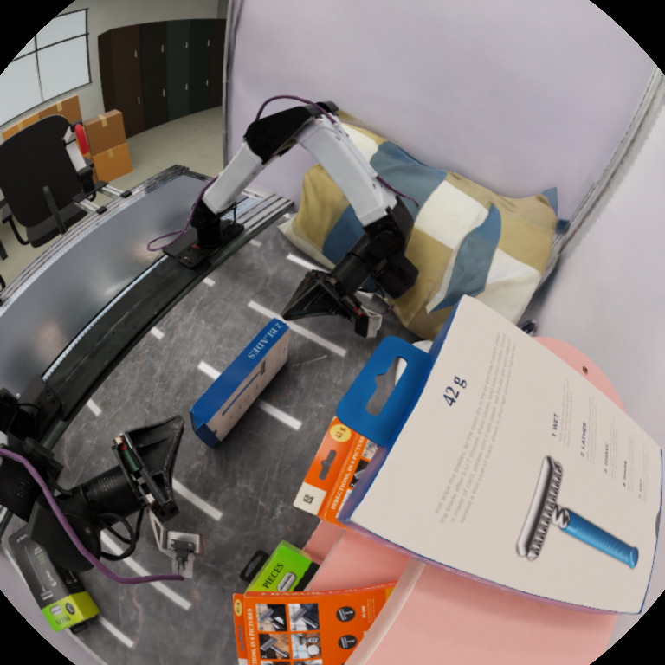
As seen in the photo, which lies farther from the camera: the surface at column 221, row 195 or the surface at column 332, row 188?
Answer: surface at column 332, row 188
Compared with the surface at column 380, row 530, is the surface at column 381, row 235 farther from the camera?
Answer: yes
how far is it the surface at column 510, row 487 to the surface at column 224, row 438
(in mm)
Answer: 441
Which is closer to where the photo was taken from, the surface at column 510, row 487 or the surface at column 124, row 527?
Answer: surface at column 510, row 487
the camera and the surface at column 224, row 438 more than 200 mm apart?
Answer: yes
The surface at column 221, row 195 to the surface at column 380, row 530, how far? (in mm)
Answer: 590
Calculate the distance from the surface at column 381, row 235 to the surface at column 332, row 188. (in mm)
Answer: 267
